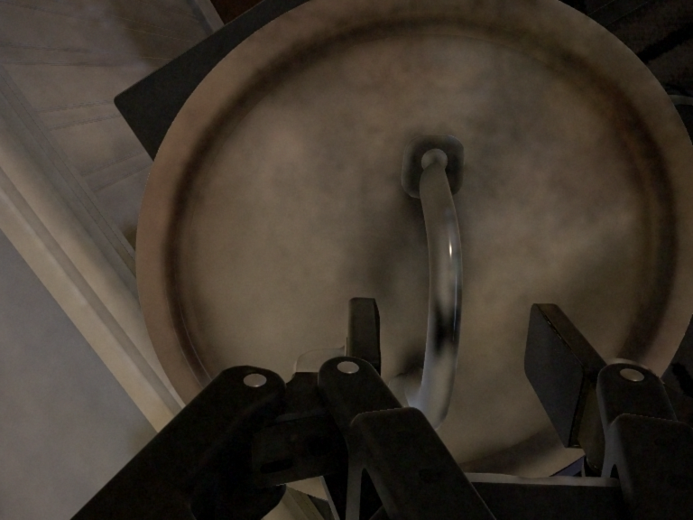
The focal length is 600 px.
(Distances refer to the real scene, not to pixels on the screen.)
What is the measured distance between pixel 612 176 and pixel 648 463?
0.419 ft

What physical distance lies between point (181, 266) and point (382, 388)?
11.3 cm

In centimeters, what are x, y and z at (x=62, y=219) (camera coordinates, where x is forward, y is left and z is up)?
(28.8, 13.6, 1.9)

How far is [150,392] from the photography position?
300 millimetres

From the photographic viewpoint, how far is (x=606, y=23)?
24.3 cm

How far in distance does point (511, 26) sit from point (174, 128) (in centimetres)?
10.6

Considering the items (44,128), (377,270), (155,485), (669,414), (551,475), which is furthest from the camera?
(44,128)

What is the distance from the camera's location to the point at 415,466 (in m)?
0.09

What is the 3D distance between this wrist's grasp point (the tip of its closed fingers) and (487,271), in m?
0.04

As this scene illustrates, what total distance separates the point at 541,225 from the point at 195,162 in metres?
0.11

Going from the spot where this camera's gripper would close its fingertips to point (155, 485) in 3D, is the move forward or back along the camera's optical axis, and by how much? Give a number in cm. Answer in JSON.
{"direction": "back", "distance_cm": 8.2}

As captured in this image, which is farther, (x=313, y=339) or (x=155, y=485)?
(x=313, y=339)

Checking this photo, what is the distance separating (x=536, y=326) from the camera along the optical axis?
0.524ft

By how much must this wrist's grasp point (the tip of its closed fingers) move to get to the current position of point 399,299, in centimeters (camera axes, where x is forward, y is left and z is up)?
(3.1, 1.1, 0.7)

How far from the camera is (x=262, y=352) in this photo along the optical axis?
0.21m

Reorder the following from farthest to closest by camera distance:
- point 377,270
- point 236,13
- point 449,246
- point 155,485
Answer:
1. point 236,13
2. point 377,270
3. point 449,246
4. point 155,485

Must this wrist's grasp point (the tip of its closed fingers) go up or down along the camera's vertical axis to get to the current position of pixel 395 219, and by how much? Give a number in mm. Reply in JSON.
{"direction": "up", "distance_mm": 33}

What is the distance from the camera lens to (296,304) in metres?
0.20

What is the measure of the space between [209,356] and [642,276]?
15.6cm

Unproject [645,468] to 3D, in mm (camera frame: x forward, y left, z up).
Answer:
(88, -44, -30)

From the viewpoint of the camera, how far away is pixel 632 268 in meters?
0.21

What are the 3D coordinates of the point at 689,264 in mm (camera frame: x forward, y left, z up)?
(203, -116, -1)

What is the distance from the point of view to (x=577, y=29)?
176 mm

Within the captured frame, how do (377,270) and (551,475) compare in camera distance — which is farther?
(551,475)

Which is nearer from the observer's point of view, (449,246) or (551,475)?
(449,246)

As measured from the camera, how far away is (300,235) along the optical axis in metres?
0.19
